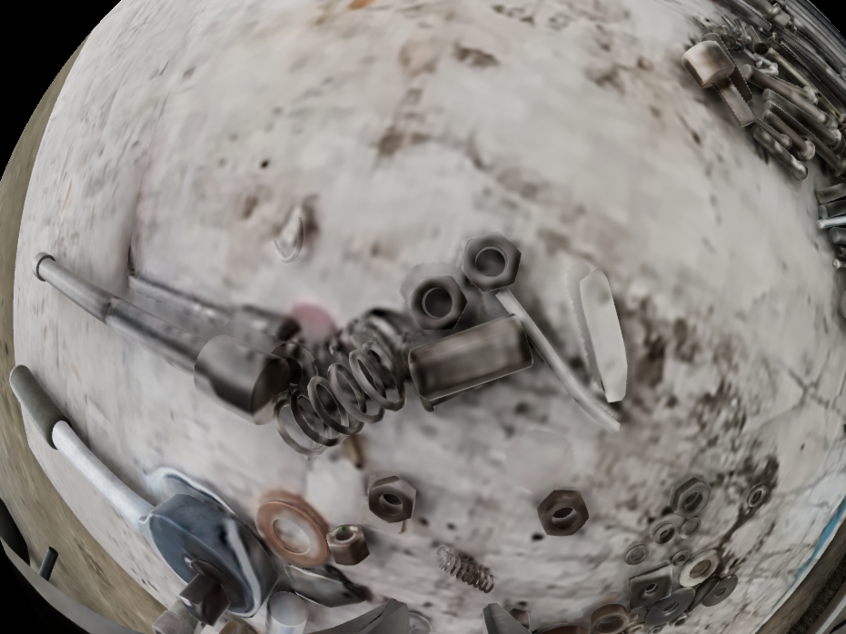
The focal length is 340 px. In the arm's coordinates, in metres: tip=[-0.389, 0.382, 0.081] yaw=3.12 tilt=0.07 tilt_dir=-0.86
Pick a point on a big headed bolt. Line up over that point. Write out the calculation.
Big headed bolt: pixel (708, 71)
Spot straight below the gripper: (447, 561)
Error right in the picture: about 0.083 m
Error up in the picture: about 0.163 m
Picture right, in the arm's axes = (cos(yaw), sin(yaw)) = (cos(3.12), sin(3.12)) = (-1.000, 0.022)
Picture up, in the arm's axes = (-sin(yaw), cos(yaw)) = (-0.022, -1.000)
Move = error right * picture right + error up * picture up = 0.083 * (-1.000, 0.022) + 0.163 * (-0.022, -1.000) = (-0.087, -0.161) m
Goal = tip + move = (-0.389, 0.382) + (-0.087, -0.161) = (-0.476, 0.221) m
Length of the move = sqrt((-0.087)^2 + (-0.161)^2) = 0.183 m
Already lined up (within 0.02 m)? 0.183 >= 0.02, so no
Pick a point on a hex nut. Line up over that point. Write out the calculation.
Hex nut: pixel (509, 278)
Spot straight below the gripper: (447, 561)
Error right in the picture: about 0.017 m
Error up in the picture: about 0.091 m
Picture right, in the arm's axes = (cos(yaw), sin(yaw)) = (cos(3.12), sin(3.12)) = (-1.000, 0.022)
Picture up, in the arm's axes = (-sin(yaw), cos(yaw)) = (-0.022, -1.000)
Move = error right * picture right + error up * picture up = 0.017 * (-1.000, 0.022) + 0.091 * (-0.022, -1.000) = (-0.019, -0.091) m
Goal = tip + move = (-0.389, 0.382) + (-0.019, -0.091) = (-0.408, 0.291) m
Length of the move = sqrt((-0.019)^2 + (-0.091)^2) = 0.093 m
Already lined up (within 0.02 m)? 0.093 >= 0.02, so no
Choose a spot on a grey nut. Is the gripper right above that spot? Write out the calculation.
Grey nut: pixel (700, 502)
Spot straight below the gripper: (447, 561)
Error right in the picture: about 0.087 m
Error up in the picture: about 0.022 m
Picture right, in the arm's axes = (cos(yaw), sin(yaw)) = (cos(3.12), sin(3.12)) = (-1.000, 0.022)
Picture up, in the arm's axes = (-sin(yaw), cos(yaw)) = (-0.022, -1.000)
Move = error right * picture right + error up * picture up = 0.087 * (-1.000, 0.022) + 0.022 * (-0.022, -1.000) = (-0.087, -0.020) m
Goal = tip + move = (-0.389, 0.382) + (-0.087, -0.020) = (-0.476, 0.362) m
Length of the move = sqrt((-0.087)^2 + (-0.020)^2) = 0.089 m
Lined up (within 0.02 m)? 0.089 >= 0.02, so no
